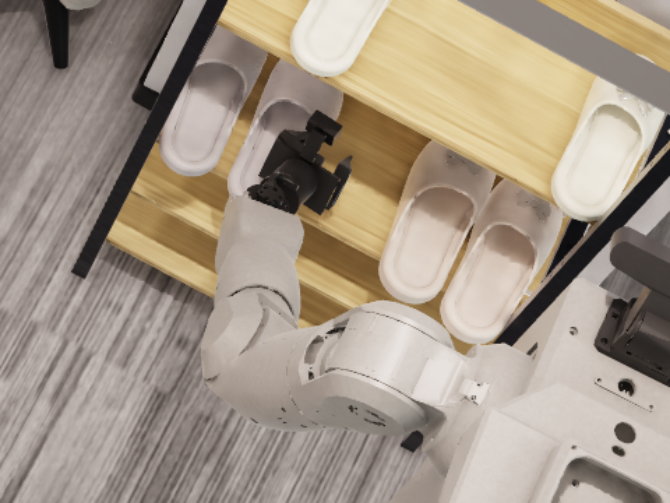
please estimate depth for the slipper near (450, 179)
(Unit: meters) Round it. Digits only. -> 4.1
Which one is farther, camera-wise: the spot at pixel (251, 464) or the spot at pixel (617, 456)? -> spot at pixel (251, 464)
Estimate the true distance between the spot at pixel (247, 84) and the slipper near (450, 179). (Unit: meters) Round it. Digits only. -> 0.3
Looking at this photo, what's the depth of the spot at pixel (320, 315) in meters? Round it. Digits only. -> 4.4
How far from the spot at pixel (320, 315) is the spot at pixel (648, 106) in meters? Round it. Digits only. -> 0.8
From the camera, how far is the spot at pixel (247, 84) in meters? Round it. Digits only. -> 4.1
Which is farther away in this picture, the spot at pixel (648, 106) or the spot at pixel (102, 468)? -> spot at pixel (102, 468)
